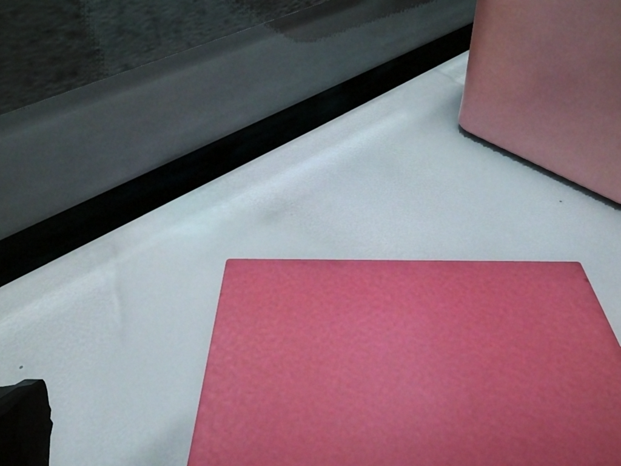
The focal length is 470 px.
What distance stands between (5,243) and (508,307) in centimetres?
17.2

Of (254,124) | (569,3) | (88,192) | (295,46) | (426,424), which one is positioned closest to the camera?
(426,424)

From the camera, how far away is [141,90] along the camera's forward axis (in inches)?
6.20

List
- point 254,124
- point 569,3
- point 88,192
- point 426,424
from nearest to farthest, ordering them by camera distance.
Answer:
point 426,424
point 569,3
point 88,192
point 254,124

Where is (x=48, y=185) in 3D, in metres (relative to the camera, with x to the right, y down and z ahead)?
(-0.086, -0.016, 0.154)

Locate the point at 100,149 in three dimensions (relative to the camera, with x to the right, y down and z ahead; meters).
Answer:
(-0.071, -0.028, 0.160)

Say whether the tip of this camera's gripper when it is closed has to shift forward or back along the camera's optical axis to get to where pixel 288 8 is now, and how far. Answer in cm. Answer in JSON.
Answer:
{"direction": "forward", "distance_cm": 8.2}

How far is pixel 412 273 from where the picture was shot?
7.7cm

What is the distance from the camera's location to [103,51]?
4.90 inches

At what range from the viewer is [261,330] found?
0.070 m

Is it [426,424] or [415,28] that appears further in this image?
[415,28]

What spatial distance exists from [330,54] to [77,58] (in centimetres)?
11.4

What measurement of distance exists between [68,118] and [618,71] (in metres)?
0.171

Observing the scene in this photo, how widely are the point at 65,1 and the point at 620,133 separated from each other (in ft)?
0.550

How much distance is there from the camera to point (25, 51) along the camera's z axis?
0.369ft

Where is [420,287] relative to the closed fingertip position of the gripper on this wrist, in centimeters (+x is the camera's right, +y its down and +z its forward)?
(1.5, -2.1, 0.1)

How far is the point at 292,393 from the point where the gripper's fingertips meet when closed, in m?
0.015

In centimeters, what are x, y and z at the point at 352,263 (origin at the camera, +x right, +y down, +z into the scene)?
(0.7, 0.5, 7.8)

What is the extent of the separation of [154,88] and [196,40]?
29 mm

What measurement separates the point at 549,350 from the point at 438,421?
0.80 inches

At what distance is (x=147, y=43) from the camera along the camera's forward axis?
0.131 m

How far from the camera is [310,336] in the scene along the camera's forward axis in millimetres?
69

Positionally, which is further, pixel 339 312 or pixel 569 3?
pixel 569 3

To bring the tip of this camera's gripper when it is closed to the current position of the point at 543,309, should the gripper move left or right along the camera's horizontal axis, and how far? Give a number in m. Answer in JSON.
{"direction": "right", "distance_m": 0.033}

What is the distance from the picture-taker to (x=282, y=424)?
0.060 meters

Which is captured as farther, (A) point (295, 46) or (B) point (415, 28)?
(B) point (415, 28)

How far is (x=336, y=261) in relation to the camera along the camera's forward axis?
0.079 m
